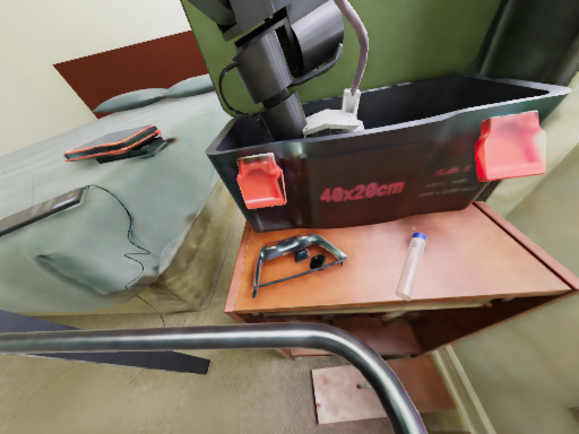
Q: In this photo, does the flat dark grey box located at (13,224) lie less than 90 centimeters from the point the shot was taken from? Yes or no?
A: yes
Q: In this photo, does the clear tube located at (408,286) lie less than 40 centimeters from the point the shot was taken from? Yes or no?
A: yes
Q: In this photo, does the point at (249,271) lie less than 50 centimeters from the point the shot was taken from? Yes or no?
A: yes
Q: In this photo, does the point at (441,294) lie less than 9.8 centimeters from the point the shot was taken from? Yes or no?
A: no
